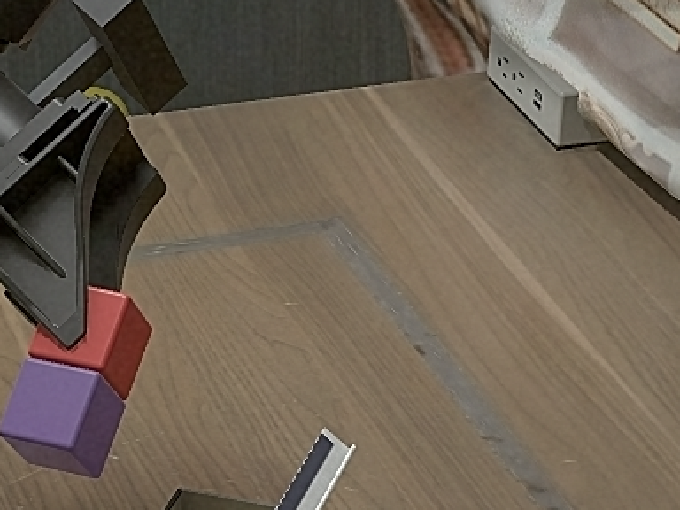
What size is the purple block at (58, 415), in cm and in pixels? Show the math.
Physical size ≈ 5.5 cm
Opposite edges: (9, 398), (114, 436)
Size in pixels = √((114 - 9)² + (436 - 398)²) = 112 px
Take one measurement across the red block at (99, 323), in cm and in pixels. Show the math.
Physical size ≈ 4.1 cm
Opposite edges: (79, 368), (114, 292)
Size in pixels = √((114 - 79)² + (368 - 292)²) = 84 px
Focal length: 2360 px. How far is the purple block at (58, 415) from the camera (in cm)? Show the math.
Distance = focal length · physical size / size in pixels = 2360 · 5.5 / 112 = 115.9 cm
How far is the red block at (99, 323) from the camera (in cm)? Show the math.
Distance = focal length · physical size / size in pixels = 2360 · 4.1 / 84 = 115.2 cm
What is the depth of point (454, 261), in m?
1.623
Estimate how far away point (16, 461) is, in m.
1.404
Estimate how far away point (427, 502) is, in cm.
137.2
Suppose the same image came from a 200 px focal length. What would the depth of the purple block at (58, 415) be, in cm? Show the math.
Distance = focal length · physical size / size in pixels = 200 · 5.5 / 112 = 9.8 cm
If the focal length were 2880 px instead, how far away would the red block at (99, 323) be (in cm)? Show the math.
Distance = focal length · physical size / size in pixels = 2880 · 4.1 / 84 = 140.6 cm
